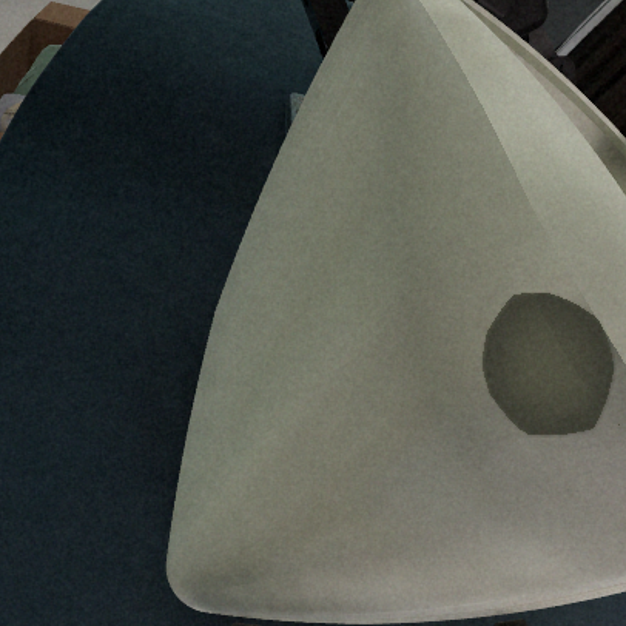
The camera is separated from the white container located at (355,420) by 2.4cm.
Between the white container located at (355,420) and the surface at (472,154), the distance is 1.6cm.
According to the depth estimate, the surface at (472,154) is 2.1cm from the camera.
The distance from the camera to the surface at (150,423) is 18.9cm.
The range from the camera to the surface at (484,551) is 1.9cm.
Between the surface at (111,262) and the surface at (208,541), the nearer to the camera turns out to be the surface at (208,541).
